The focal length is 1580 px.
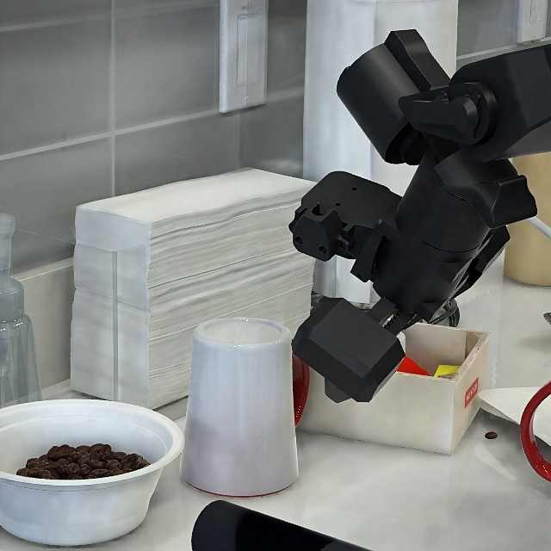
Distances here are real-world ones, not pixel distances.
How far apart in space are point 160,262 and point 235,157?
0.290 metres

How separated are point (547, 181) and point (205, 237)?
0.485 metres

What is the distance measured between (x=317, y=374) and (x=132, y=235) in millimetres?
184

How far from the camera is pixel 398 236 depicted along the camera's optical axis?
3.227 feet

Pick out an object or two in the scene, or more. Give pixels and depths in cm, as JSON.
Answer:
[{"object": "coffee beans", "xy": [115, 461], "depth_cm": 112.5}, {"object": "red white mug", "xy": [249, 399], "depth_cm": 113.3}]

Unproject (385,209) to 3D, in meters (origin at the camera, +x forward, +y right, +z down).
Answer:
(1.014, 0.070, -0.042)

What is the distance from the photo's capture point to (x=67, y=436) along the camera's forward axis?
115.6 cm

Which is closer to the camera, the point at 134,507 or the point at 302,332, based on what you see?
the point at 302,332

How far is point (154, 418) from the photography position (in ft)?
3.729

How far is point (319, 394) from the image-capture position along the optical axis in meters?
1.257

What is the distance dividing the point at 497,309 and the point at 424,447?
15.45 inches

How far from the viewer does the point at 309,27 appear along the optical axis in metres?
1.455

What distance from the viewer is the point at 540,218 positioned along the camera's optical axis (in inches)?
65.44

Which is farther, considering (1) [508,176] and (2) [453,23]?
(2) [453,23]

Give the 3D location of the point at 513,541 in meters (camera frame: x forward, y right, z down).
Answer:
(1.092, 0.164, 0.184)

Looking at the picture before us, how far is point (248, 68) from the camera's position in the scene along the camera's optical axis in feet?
4.965

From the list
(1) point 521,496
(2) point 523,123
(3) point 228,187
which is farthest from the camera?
(3) point 228,187

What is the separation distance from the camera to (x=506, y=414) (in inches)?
49.36
